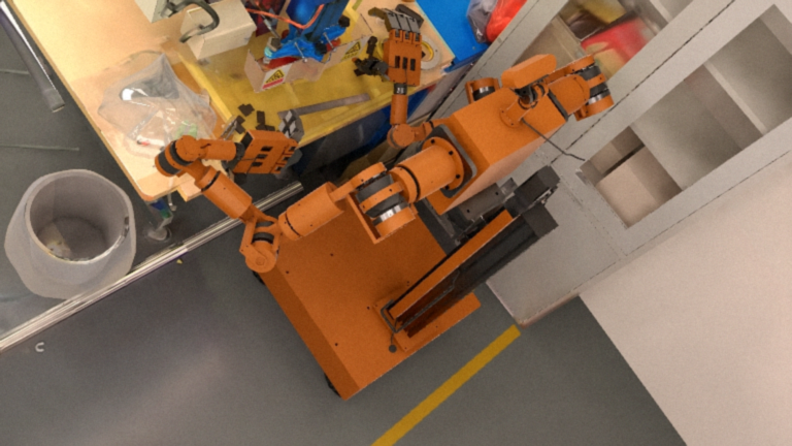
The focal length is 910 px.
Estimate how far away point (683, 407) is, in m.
3.654
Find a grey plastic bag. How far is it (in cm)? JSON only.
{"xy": [482, 12], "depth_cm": 309.4}
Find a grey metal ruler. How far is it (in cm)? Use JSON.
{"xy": [352, 101], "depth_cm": 277.9}
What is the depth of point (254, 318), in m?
3.223
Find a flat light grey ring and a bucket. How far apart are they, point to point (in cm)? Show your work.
Flat light grey ring: at (426, 66), depth ≈ 294.4 cm
Bucket: at (56, 240), depth ≈ 305.6 cm
Difference across the image ≈ 136.0 cm
Depth difference = 305.6 − 294.4 = 11.2 cm
Straight-line distance = √(difference across the image² + depth difference²) = √(136.0² + 11.2²) = 136.5 cm
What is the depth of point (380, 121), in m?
3.511
